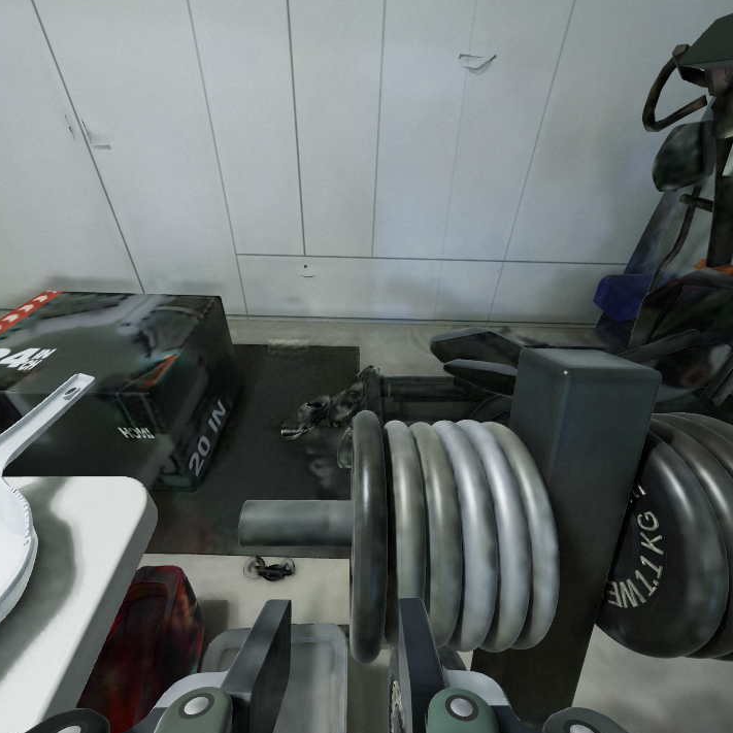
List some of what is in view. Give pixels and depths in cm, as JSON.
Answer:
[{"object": "barbell plate", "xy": [371, 619], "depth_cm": 15.0}, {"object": "clips", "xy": [279, 571], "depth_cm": 112.4}]

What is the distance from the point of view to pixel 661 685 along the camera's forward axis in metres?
0.956

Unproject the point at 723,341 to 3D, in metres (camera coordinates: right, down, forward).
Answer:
(1.280, -0.085, 1.267)

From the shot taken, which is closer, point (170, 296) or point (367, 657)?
point (367, 657)

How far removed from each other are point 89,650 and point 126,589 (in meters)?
0.055

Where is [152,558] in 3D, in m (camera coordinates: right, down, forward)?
(-0.699, 0.629, 1.168)

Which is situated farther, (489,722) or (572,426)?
(572,426)

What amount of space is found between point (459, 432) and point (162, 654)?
0.920m

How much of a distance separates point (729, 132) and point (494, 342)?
0.846 metres

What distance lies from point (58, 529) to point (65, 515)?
0.015 metres

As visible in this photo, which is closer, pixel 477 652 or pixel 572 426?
pixel 572 426

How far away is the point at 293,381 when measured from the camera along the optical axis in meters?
1.884

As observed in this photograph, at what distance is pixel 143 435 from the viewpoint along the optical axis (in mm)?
1158

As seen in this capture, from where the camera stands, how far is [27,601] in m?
0.314

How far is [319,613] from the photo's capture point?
3.479 feet

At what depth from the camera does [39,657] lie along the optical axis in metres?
0.284

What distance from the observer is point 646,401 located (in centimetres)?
17.4

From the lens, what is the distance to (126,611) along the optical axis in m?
0.827
